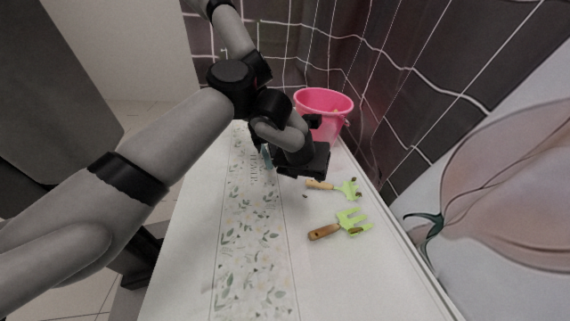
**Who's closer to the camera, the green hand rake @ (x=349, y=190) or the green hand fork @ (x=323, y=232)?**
green hand fork

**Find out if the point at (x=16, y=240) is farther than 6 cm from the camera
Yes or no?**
Yes.

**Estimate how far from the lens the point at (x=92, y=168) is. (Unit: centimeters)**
14.0

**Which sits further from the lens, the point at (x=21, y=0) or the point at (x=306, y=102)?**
point at (x=306, y=102)

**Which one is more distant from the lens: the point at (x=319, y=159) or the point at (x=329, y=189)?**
point at (x=329, y=189)

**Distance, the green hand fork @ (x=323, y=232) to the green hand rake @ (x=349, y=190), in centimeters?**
17.7

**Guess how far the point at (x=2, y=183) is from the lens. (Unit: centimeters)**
30.4

